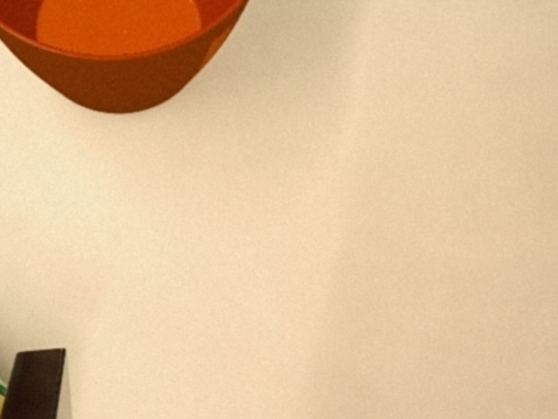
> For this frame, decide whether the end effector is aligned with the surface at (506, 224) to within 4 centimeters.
Nope.
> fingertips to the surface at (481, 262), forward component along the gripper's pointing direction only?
About 13.0 centimeters along the axis.
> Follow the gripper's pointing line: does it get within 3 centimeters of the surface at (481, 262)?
Nope.
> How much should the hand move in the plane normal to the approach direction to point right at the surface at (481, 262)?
You'd move 6.1 centimeters to the right and 3.4 centimeters down.
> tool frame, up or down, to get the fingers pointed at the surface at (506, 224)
In gripper coordinates, pointing straight at the surface at (506, 224) requires the gripper to move down.
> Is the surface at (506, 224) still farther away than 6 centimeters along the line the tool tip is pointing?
Yep.
